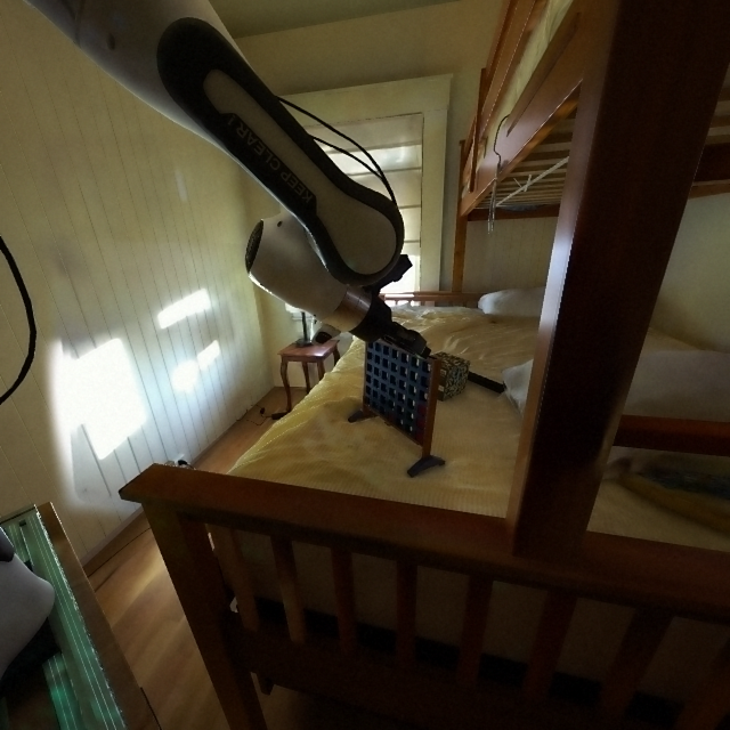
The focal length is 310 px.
Q: From where this photo was taken, how far away is the blue gameboard at column 381, row 351? Answer in a sentence.
A: Seen from the camera, the blue gameboard at column 381, row 351 lies at a depth of 29.8 inches.
Q: Find the depth of the spot at column 2, row 558. Answer in a sentence.
A: The spot at column 2, row 558 sits 13.3 inches from the camera.
Q: Is the spot at column 79, row 234 nearer to the point the photo was taken from than the bedside table at column 326, row 349? (Y/N)
A: Y
Q: What distance separates the spot at column 707, row 86 from the camera? Answer in a sentence.
A: Seen from the camera, the spot at column 707, row 86 lies at a depth of 7.6 inches.
Q: How far into the scene is the spot at column 162, row 173, counting from the camera? Answer in a sentence.
A: The camera sees the spot at column 162, row 173 at a depth of 66.3 inches.
Q: If you measured straight from the blue gameboard at column 381, row 351 to the bedside table at column 326, row 349 with a ruler, what would you get? Answer in a sentence.
A: Between the blue gameboard at column 381, row 351 and the bedside table at column 326, row 349, the distance is 64.4 inches.
